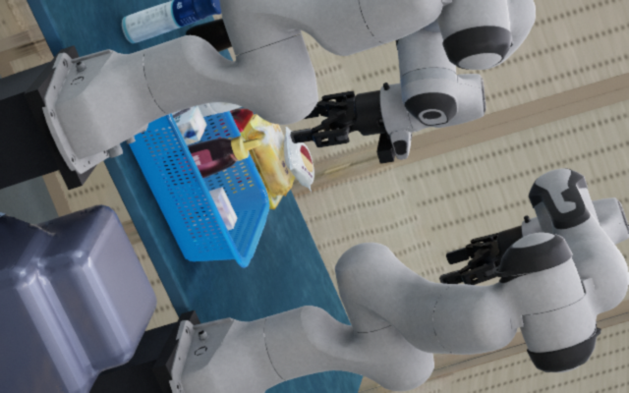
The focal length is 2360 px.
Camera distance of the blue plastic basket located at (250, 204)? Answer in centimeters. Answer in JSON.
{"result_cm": 423}

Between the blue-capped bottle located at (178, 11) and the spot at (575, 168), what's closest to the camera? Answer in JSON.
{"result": "blue-capped bottle located at (178, 11)"}

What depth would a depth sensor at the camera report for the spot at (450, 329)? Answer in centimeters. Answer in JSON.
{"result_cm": 364}

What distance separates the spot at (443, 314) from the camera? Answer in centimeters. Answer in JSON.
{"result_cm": 365}

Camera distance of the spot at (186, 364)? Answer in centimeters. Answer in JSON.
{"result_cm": 386}

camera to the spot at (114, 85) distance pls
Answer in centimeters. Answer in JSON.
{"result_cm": 371}

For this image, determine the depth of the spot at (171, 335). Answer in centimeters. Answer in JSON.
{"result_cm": 392}

